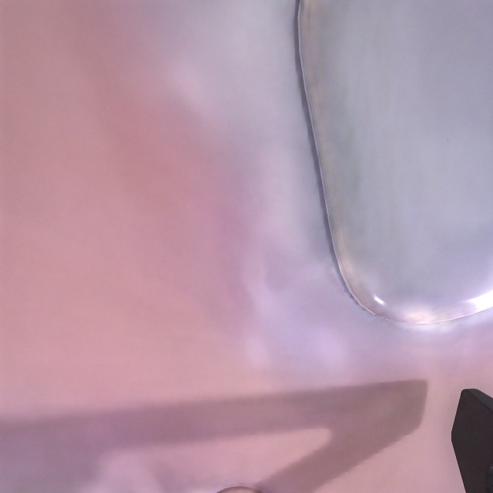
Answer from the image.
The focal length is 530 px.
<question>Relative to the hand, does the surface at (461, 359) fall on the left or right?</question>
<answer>right</answer>
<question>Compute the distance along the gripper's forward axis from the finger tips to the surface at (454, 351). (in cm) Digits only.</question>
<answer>0.5</answer>
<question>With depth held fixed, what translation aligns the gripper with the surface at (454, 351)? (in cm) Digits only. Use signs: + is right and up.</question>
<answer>[5.0, 1.1]</answer>
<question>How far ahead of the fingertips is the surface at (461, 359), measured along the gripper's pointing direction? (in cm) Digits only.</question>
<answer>0.6</answer>
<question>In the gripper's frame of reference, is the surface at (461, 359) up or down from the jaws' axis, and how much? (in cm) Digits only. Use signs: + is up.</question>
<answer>0.9</answer>
